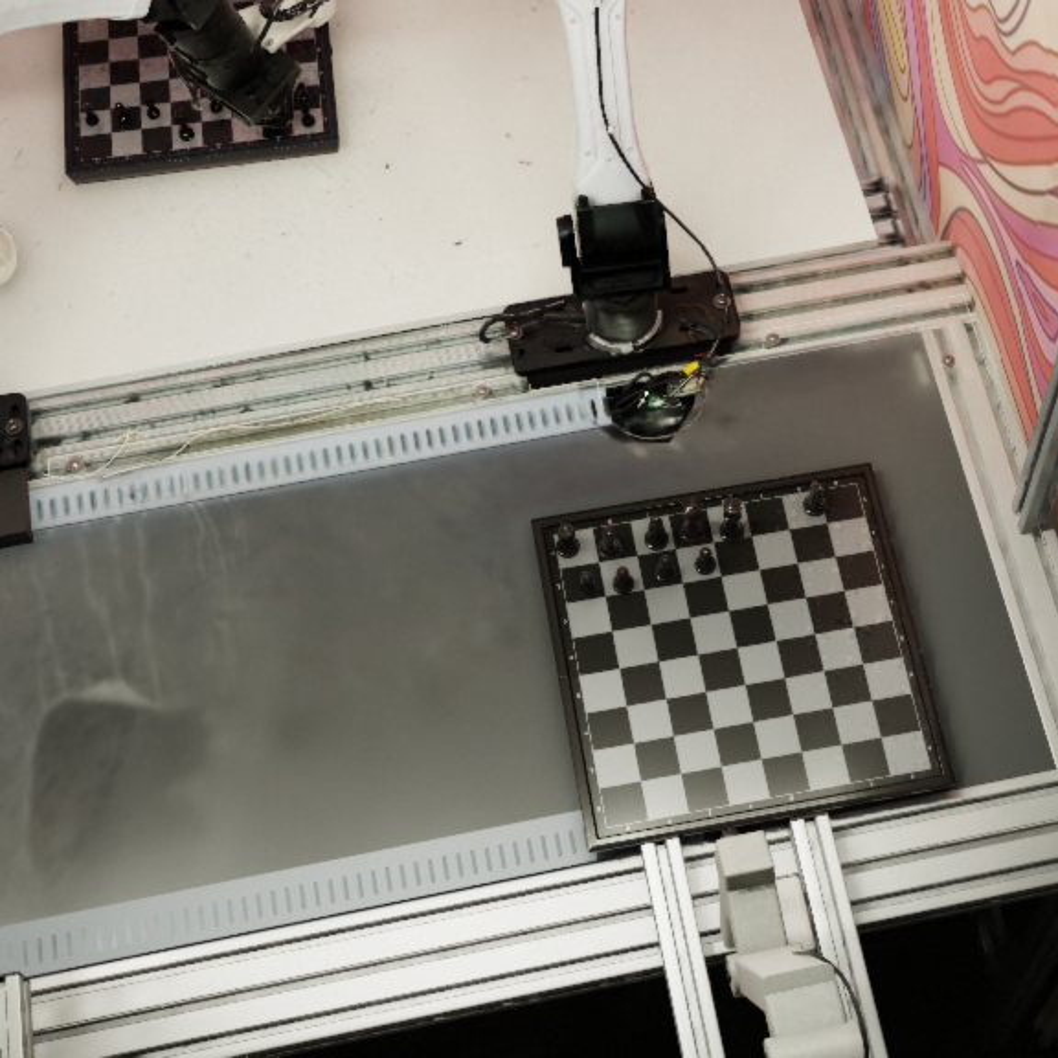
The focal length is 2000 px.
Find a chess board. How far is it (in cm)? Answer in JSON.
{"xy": [799, 706], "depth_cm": 157.9}
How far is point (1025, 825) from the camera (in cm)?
155.5
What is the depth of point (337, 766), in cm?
157.5
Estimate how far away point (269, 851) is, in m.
1.543
